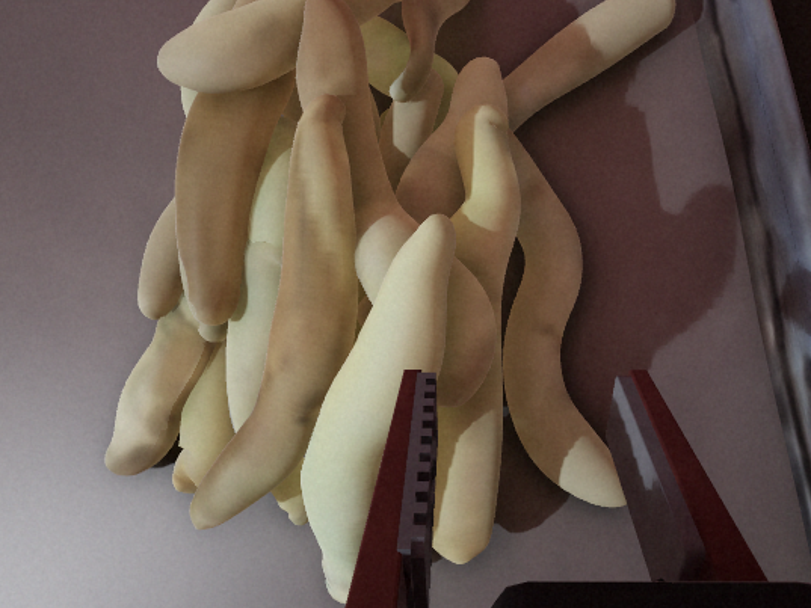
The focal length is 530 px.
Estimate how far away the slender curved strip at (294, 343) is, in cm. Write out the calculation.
Actual size ≈ 12.4 cm
Edge pixels: (248, 506), (347, 156)
Size in the image = sqrt((347 - 248)^2 + (506 - 156)^2) = 364 px
Depth = focal length * actual size / size in the image = 530 * 12.4 / 364 = 18.1 cm
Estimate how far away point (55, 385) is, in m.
0.243
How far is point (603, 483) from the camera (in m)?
0.192
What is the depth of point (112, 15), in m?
0.302
